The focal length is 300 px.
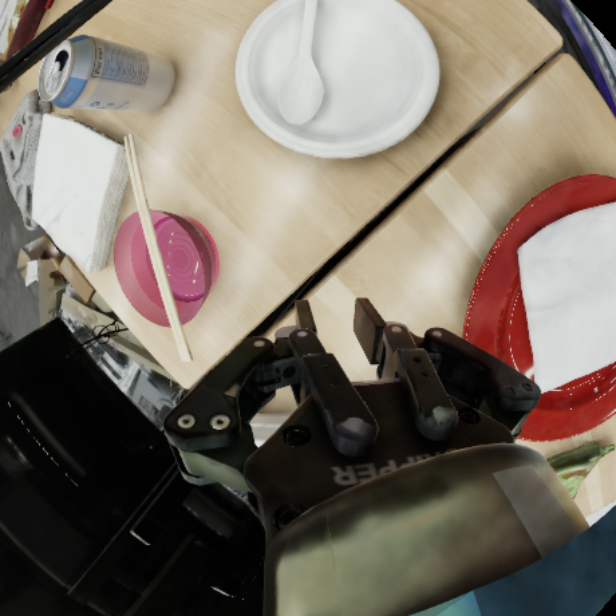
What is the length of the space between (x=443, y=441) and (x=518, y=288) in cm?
20.6

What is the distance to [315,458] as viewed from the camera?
0.233ft

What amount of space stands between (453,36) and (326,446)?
0.934ft

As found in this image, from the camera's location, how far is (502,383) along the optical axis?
94mm

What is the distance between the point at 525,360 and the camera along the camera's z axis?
23.6 cm

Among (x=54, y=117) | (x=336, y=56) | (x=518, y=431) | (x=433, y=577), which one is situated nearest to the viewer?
(x=433, y=577)

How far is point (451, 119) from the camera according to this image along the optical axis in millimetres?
184

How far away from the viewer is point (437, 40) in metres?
0.157

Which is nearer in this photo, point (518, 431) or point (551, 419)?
point (518, 431)

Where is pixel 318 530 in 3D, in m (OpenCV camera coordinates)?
(0.003, 0.036, 0.040)

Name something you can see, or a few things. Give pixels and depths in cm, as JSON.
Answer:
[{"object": "white napkin", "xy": [573, 299], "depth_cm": 19.7}, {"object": "red plate", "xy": [508, 328], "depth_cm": 23.1}, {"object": "white plastic utensil", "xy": [295, 107], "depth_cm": 19.8}, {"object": "silver drink can", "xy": [143, 81], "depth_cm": 18.1}, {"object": "white plate", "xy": [375, 106], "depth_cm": 18.7}]

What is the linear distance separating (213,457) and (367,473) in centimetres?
4.2

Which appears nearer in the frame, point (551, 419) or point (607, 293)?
point (607, 293)

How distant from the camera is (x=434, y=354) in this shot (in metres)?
0.125

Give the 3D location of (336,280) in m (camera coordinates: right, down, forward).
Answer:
(0.025, -0.024, 0.265)

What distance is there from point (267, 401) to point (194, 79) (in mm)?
287

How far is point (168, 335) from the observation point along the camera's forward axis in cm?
35.2

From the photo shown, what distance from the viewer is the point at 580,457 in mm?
231
